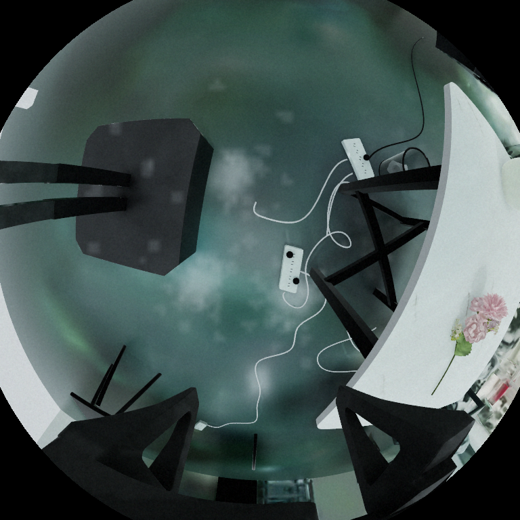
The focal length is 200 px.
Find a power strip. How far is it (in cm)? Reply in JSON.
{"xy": [286, 280], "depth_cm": 95.2}
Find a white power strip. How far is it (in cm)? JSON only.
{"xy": [356, 157], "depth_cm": 79.3}
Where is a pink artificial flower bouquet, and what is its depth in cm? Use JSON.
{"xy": [463, 338], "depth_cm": 21.7}
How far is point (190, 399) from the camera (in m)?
0.08
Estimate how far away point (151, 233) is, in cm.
67.1
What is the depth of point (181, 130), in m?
0.57
